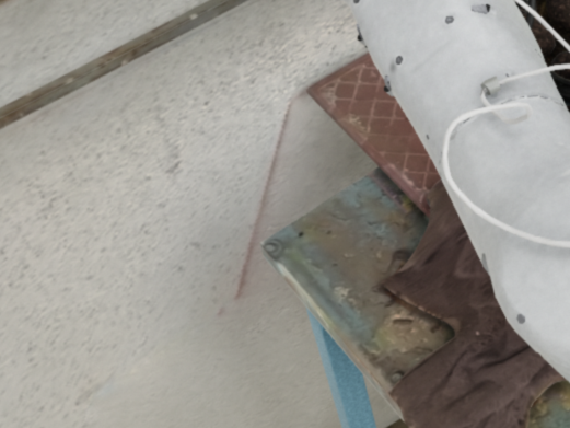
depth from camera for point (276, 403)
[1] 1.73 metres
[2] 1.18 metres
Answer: [1]
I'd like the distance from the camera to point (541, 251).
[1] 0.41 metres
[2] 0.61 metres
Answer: [2]
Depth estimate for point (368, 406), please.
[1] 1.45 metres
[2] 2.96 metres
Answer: [1]
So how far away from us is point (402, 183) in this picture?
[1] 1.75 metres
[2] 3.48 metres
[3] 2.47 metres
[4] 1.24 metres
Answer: [4]
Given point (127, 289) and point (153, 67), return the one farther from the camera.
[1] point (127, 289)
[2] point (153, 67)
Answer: [1]
